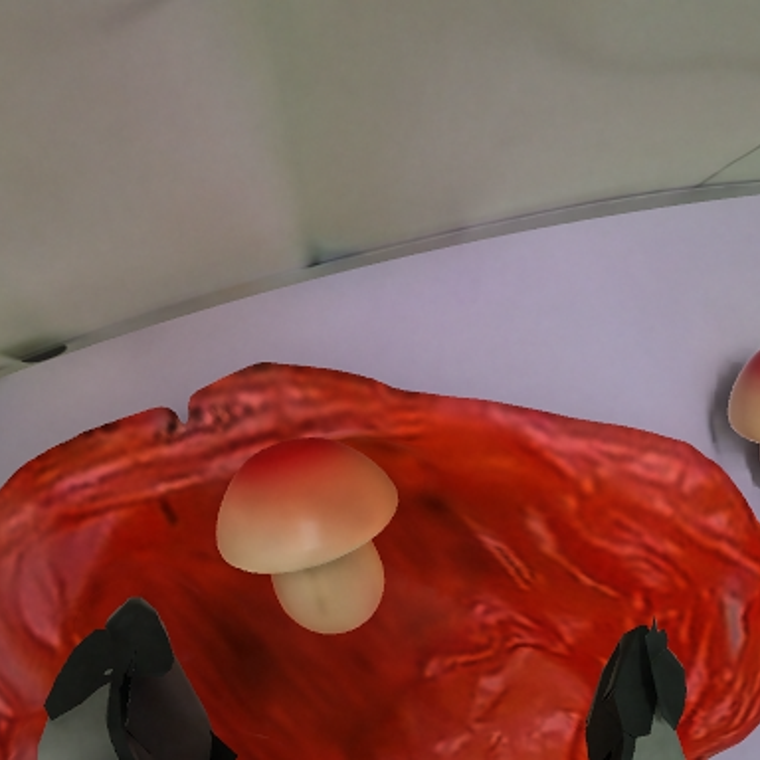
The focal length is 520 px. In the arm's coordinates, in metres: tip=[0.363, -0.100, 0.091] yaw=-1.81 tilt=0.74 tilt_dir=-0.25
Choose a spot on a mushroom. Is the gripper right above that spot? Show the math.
Mushroom: at (305, 497)
Spot straight below the gripper: (395, 567)
Offset right in the picture ≈ -0.028 m
Offset up in the picture ≈ 0.031 m
Picture right, in the arm's axes = (cos(yaw), sin(yaw)) = (cos(-1.81), sin(-1.81)) = (-0.237, -0.972)
Picture up, in the arm's axes = (-sin(yaw), cos(yaw)) = (0.972, -0.237)
Move = offset right × picture right + offset up × picture up = -0.028 × (-0.237, -0.972) + 0.031 × (0.972, -0.237) = (0.037, 0.020) m
Target = tip + move = (0.363, -0.100) + (0.037, 0.020) = (0.400, -0.080) m
Distance to move = √(0.037² + 0.020²) = 0.042 m
Lined up (within 0.02 m)? 0.042 ≥ 0.02, so no
